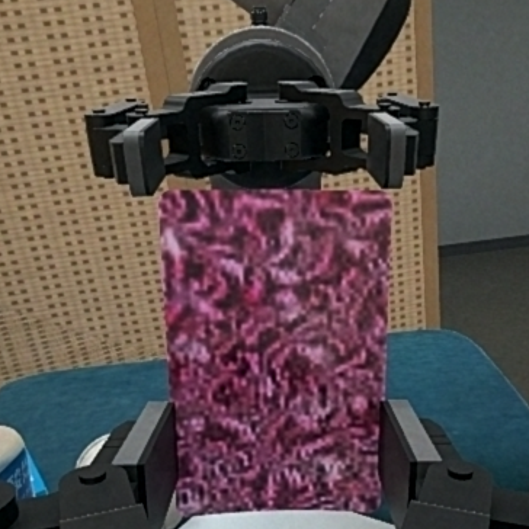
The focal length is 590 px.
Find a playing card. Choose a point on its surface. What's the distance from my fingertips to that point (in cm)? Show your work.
Where the fingertips would meet: pixel (279, 440), depth ≈ 15.3 cm
Playing card: pixel (240, 278), depth ≈ 14.5 cm
Forward = object depth - fingertip depth = 14.5 - 15.3 = -0.8 cm
Right of the fingertips ≈ -0.9 cm
Down from the fingertips ≈ -4.1 cm
Straight-line distance = √(forward² + right² + down²) = √((-0.8)² + (-0.9)² + (-4.1)²) = 4.3 cm
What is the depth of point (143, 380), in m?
0.859
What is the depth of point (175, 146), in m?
0.251
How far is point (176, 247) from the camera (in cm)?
14.0
